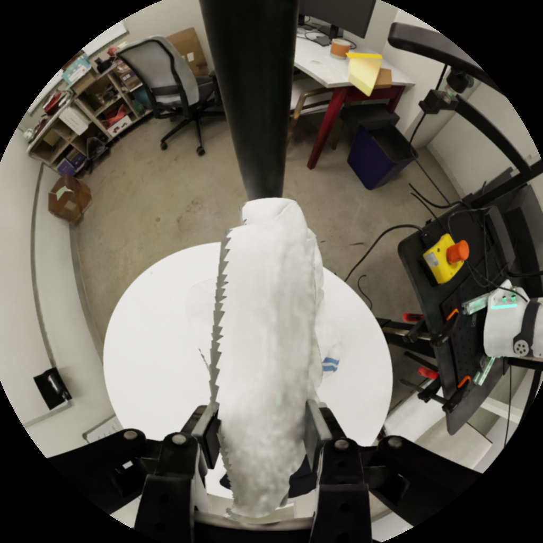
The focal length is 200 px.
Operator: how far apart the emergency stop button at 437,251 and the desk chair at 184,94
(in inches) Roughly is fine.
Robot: 57
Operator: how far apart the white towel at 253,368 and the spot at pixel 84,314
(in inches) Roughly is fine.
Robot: 72
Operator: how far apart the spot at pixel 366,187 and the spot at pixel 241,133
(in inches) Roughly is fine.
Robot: 58
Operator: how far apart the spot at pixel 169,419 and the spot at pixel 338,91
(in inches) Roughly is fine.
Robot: 57
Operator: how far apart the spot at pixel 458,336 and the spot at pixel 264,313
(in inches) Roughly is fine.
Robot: 20
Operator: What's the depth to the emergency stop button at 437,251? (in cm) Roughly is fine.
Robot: 29
